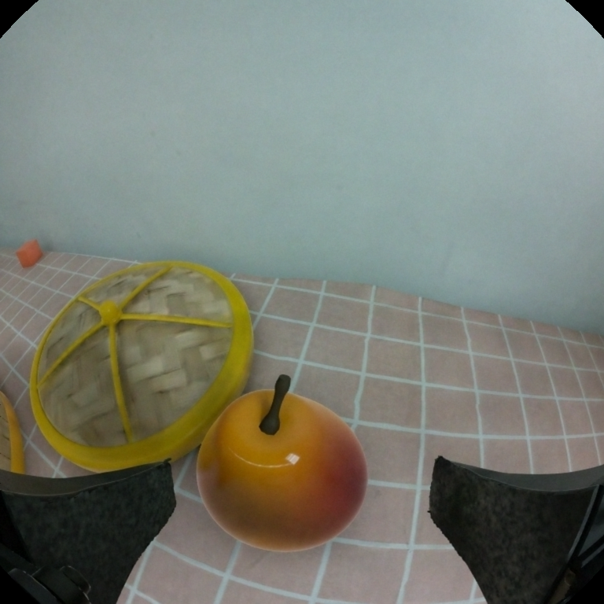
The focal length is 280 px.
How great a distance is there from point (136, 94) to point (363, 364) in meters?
0.316

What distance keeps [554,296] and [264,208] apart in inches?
12.72

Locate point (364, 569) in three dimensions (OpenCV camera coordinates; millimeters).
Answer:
(34, 144, 97)

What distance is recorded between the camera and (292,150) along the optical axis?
0.646 ft

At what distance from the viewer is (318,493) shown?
7.7 cm

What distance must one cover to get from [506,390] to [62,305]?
46.6cm

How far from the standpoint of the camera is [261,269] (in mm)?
287

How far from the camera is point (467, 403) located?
173 mm

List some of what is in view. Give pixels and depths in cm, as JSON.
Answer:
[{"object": "orange block", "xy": [25, 256], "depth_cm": 29.9}, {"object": "woven steamer lid", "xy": [160, 394], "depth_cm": 15.5}, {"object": "orange toy pear", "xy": [297, 479], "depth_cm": 7.4}]

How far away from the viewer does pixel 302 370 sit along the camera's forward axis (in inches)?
7.84

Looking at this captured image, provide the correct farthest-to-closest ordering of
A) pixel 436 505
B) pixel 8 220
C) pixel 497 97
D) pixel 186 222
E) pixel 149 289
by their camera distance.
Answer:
pixel 8 220 → pixel 186 222 → pixel 149 289 → pixel 497 97 → pixel 436 505

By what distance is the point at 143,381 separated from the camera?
0.517ft

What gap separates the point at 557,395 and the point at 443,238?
18.6 centimetres

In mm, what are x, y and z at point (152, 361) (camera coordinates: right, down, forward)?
(-102, 41, 168)

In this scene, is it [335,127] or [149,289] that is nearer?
[335,127]

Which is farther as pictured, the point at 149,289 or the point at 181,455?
the point at 149,289

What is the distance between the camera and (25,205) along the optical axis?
297 mm

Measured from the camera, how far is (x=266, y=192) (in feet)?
0.744
